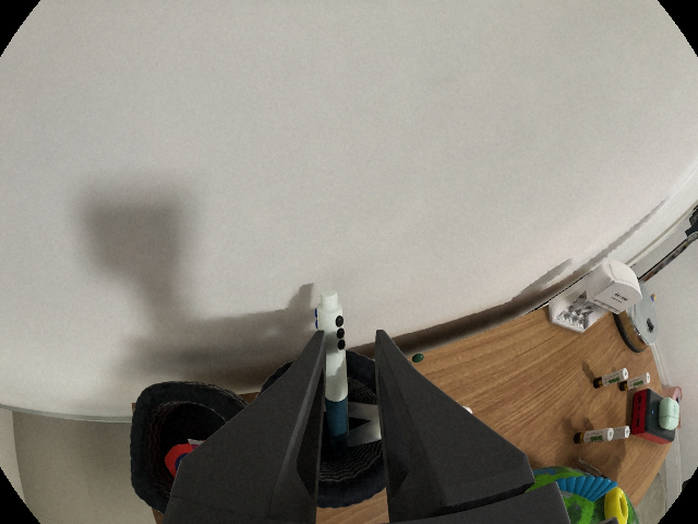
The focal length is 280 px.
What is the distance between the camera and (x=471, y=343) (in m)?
0.24

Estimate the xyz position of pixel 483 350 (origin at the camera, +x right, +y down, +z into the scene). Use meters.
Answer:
(0.131, 0.086, 0.239)

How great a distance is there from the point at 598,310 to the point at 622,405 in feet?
0.52

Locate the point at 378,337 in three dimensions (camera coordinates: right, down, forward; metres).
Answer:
(0.011, 0.027, 0.097)

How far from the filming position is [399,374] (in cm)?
7.1

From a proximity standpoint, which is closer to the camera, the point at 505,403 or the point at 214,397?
the point at 214,397

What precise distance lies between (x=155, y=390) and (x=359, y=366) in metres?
0.14

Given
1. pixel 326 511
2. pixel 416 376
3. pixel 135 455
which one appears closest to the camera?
pixel 416 376

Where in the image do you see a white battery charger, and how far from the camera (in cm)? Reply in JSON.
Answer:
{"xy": [605, 292], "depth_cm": 19.3}

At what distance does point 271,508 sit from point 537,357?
30.9 cm

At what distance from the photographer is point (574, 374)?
0.23 m

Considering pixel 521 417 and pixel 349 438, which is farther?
pixel 521 417

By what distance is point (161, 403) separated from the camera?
0.14m

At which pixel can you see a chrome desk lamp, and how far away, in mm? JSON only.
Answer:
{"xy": [644, 324], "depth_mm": 251}

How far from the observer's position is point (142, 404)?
0.13 meters

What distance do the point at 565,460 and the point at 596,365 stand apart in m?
0.13

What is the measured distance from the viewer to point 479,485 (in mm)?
32

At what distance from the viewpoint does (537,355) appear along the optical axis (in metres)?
0.24

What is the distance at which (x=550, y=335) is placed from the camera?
257 mm
